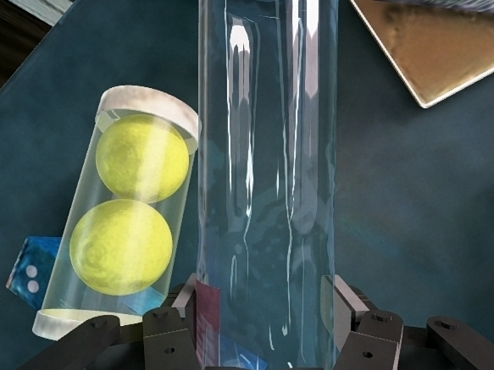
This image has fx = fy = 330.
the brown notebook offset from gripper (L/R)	4.8 inches right.
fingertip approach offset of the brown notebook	3.4 inches.
